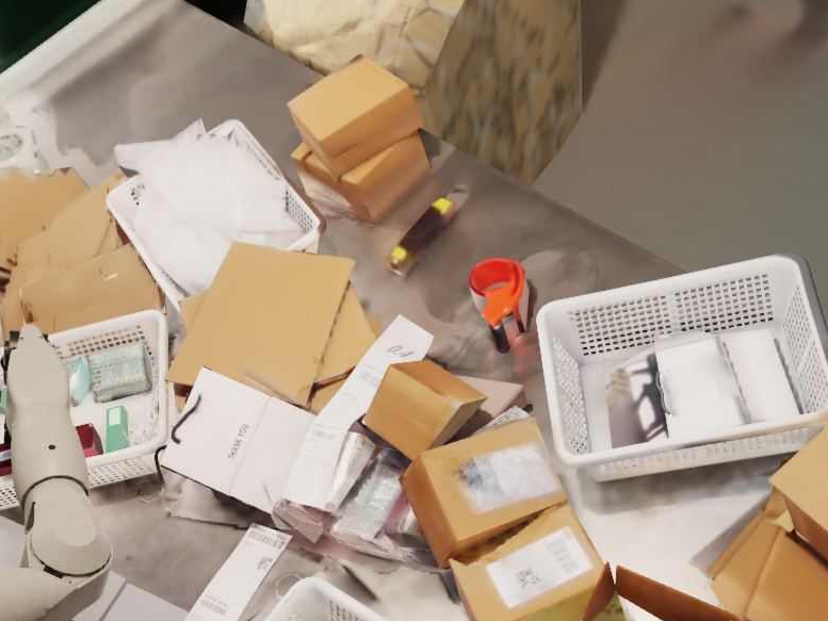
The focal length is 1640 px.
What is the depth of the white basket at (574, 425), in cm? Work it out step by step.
Physical size ≈ 29.1 cm
Opposite edges: (671, 277), (710, 464)
Apparent size = √((710 − 671)² + (464 − 277)²) = 191 px
Depth = focal length × physical size ÷ apparent size = 1640 × 29.1 ÷ 191 = 249.9 cm
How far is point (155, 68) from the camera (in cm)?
360.1
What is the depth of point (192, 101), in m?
3.470
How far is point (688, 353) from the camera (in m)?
2.539
